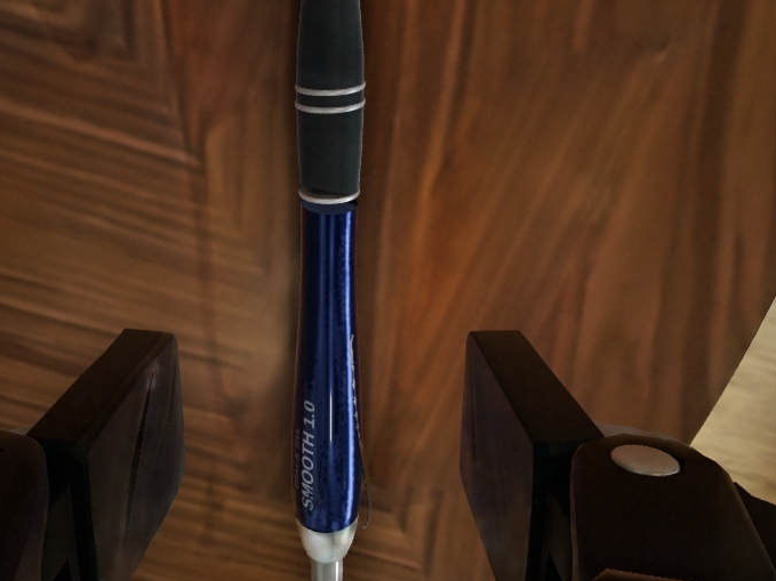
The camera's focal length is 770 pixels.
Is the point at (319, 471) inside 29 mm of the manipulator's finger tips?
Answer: no
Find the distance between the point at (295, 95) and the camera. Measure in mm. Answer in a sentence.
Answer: The distance between the lens and the point at (295, 95) is 146 mm.
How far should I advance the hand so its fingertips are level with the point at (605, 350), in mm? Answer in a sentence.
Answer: The point at (605, 350) lies ahead of the gripper tips, along the gripper axis, by 53 mm.
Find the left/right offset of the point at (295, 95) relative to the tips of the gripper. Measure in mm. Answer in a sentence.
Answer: The lateral shift required before the jaws line up with the point at (295, 95) is 6 mm to the left.
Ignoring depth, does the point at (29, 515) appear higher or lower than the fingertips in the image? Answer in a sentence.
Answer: In the image, the point at (29, 515) appears lower than the fingertips.
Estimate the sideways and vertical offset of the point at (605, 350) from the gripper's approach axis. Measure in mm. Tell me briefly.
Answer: Go 59 mm to the right and 11 mm down.
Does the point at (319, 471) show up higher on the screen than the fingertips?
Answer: No.
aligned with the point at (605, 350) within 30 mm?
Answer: no
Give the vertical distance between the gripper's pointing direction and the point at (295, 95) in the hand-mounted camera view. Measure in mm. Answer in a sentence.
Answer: According to the wrist camera, the point at (295, 95) sits relative to the claw's center line at 41 mm up.
